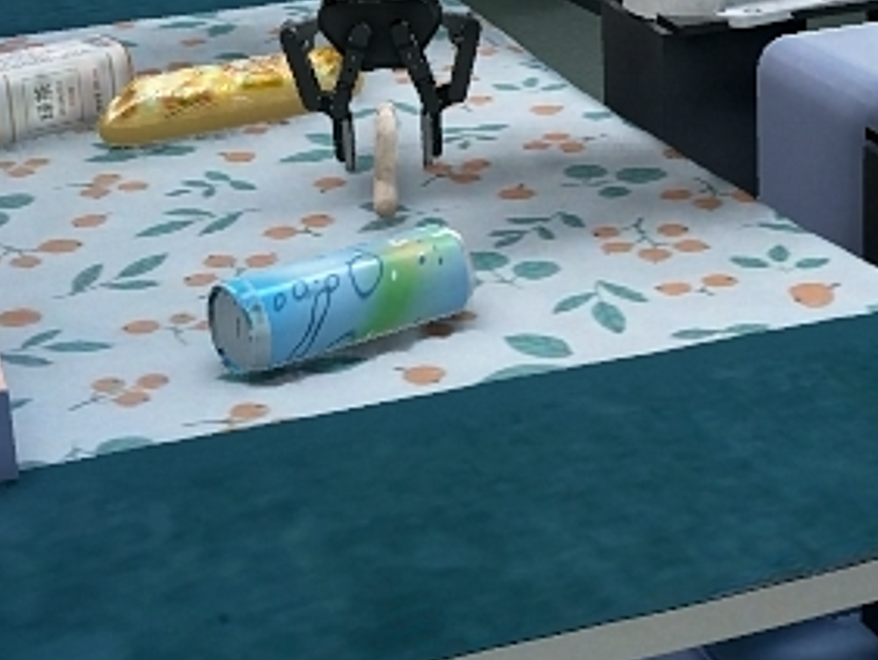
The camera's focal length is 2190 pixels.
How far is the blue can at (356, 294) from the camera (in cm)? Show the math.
Actual size ≈ 15.3 cm
Opposite edges: (212, 334), (473, 262)
Size in pixels = √((473 - 212)² + (334 - 262)²) = 271 px
Depth = focal length · actual size / size in pixels = 2190 · 15.3 / 271 = 123.6 cm
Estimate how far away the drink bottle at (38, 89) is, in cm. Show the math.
Actual size ≈ 6.4 cm
Opposite edges: (30, 50), (47, 133)
Size in pixels = √((47 - 30)² + (133 - 50)²) = 85 px
Depth = focal length · actual size / size in pixels = 2190 · 6.4 / 85 = 164.9 cm
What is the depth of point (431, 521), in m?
1.036
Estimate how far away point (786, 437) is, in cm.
111.0
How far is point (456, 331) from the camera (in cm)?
125.7
